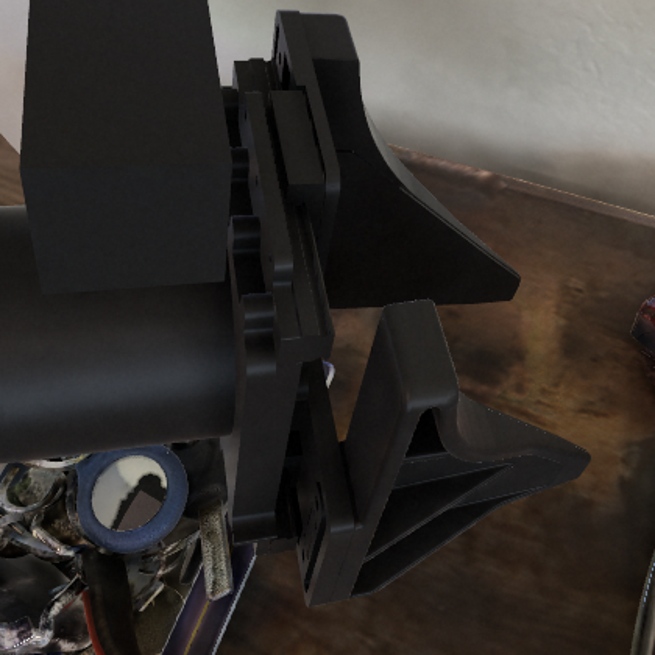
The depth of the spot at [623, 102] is 310 mm.
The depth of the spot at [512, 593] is 313 mm.
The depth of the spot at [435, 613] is 318 mm.
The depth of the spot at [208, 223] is 123 mm.
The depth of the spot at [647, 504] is 310 mm.
